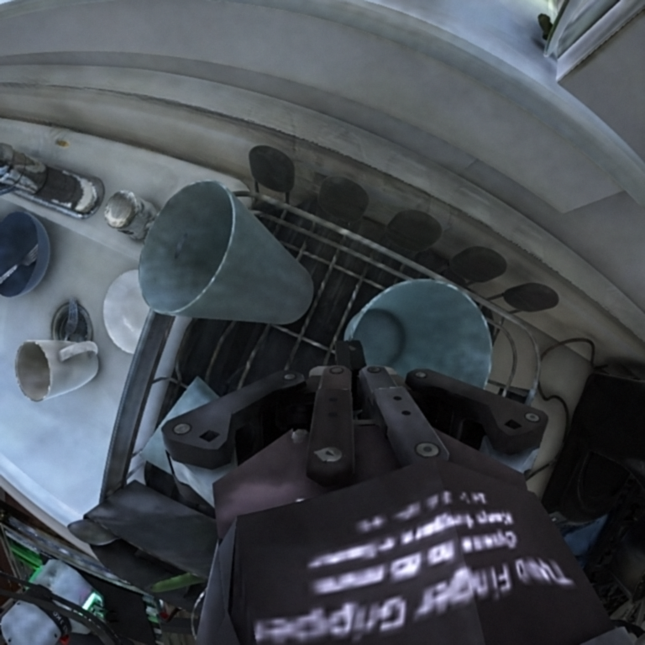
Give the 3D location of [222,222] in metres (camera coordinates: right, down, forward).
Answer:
(-0.075, -0.075, 0.237)

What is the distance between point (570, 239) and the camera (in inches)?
9.57

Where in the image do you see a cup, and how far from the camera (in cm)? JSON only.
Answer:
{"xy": [217, 282], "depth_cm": 17.2}

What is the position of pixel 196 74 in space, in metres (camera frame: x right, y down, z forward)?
(-0.114, -0.225, 0.231)

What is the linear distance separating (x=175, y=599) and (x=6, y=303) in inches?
27.74

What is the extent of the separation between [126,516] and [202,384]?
0.150 meters

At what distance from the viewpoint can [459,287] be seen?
0.788 ft

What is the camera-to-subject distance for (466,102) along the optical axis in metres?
0.149

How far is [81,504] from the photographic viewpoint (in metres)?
0.367

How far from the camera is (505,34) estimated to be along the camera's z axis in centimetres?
9.4

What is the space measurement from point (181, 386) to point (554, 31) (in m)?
0.381

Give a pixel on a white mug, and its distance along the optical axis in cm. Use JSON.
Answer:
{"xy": [55, 368], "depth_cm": 39.0}

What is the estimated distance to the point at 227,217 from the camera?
0.232 metres

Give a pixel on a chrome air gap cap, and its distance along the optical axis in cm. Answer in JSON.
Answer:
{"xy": [138, 221], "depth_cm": 29.8}

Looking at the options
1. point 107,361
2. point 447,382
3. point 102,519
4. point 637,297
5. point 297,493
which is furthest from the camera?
point 107,361

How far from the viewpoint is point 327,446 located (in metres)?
0.080

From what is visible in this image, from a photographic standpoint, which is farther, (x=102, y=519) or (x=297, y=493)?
(x=102, y=519)

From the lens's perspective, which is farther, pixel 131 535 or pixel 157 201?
pixel 157 201

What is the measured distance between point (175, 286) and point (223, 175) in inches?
7.23

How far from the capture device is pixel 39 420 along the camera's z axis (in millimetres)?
471
